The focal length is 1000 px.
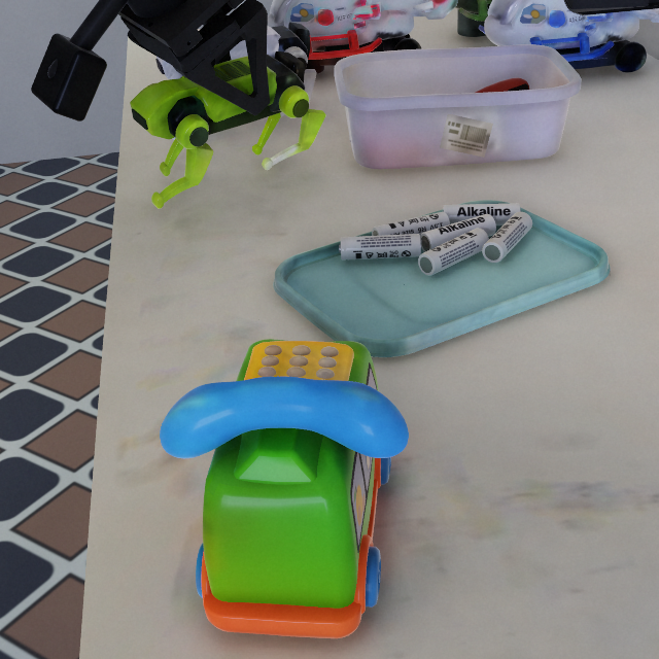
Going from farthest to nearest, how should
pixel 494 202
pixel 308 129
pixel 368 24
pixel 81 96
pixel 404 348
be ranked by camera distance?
pixel 368 24, pixel 308 129, pixel 494 202, pixel 81 96, pixel 404 348

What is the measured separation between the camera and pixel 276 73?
2.304ft

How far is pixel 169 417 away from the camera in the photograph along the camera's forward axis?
1.126 ft

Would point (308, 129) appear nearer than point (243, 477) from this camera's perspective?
No

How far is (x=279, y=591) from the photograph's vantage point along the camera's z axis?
13.93 inches

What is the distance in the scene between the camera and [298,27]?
0.834 meters

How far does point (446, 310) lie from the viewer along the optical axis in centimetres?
55.7

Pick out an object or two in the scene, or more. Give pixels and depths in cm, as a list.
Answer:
- green toy [188,114]: 66.8 cm
- translucent plastic bin [443,113]: 72.1 cm
- white battery [499,246]: 59.6 cm

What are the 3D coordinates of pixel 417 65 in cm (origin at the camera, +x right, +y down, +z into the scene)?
(7.2, -21.6, 82.0)

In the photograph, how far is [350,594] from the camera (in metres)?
0.353

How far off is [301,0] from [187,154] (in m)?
0.302

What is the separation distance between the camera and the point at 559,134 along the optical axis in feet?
2.442

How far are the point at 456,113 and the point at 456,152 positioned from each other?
0.101 ft

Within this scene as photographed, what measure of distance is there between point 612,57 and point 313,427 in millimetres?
699

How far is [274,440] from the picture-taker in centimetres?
34.3

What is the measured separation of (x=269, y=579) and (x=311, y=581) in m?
0.015

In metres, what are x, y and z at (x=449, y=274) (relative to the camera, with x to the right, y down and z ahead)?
(0.071, -0.033, 0.594)

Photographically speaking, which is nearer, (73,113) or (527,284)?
(527,284)
